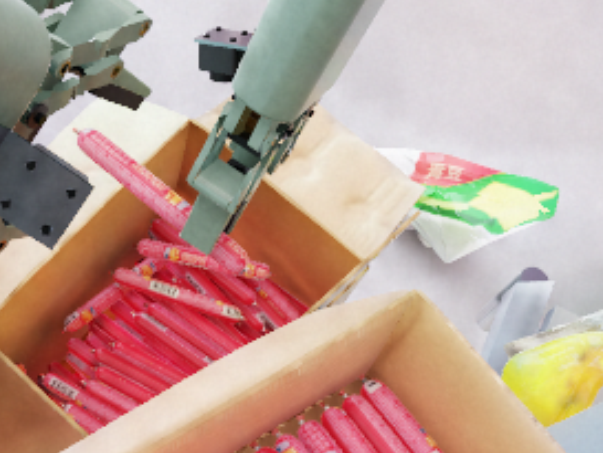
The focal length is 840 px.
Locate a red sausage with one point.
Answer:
(140, 175)

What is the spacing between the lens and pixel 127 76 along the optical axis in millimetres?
359

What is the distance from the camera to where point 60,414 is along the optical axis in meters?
0.661

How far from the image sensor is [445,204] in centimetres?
103.6

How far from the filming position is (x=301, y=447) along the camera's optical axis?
1.606ft

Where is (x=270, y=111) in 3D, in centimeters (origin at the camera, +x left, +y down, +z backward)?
(1.8, -5.8, -44.9)

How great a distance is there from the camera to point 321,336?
1.491 ft

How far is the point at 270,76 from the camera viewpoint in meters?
0.440

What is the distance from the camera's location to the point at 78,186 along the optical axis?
28.3 cm

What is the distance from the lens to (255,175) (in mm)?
495

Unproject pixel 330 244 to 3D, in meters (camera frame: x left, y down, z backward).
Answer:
(-0.024, 0.018, -0.800)
